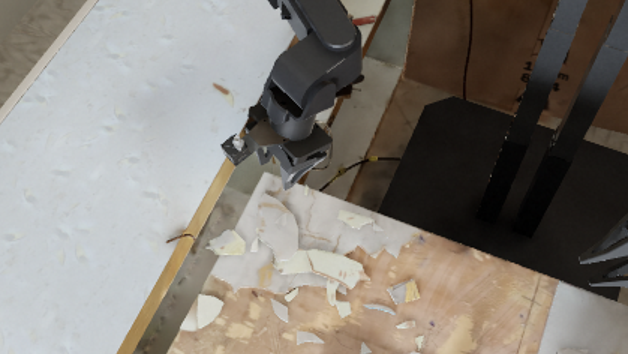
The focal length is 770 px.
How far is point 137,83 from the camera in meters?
1.092

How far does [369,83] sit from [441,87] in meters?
0.238

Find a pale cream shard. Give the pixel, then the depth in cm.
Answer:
(222,246), 111.8 cm

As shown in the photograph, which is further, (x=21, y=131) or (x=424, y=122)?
(x=424, y=122)

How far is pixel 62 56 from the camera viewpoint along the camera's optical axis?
1.118m

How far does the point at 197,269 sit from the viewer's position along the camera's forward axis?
138.9 centimetres

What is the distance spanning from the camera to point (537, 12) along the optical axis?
206.1cm

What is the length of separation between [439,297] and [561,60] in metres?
0.548

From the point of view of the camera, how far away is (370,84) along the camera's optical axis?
2388 millimetres

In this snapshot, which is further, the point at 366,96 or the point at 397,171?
the point at 366,96

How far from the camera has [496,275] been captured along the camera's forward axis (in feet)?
3.604

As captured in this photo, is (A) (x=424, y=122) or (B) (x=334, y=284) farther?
(A) (x=424, y=122)

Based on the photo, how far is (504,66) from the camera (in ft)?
7.457

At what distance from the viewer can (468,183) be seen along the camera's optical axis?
1.972 metres

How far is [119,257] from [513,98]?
66.94 inches

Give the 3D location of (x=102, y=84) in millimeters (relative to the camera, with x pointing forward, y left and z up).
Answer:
(1091, 300, 131)

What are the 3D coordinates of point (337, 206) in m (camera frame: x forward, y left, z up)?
(1.155, -0.036, -0.044)

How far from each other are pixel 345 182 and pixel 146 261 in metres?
1.295
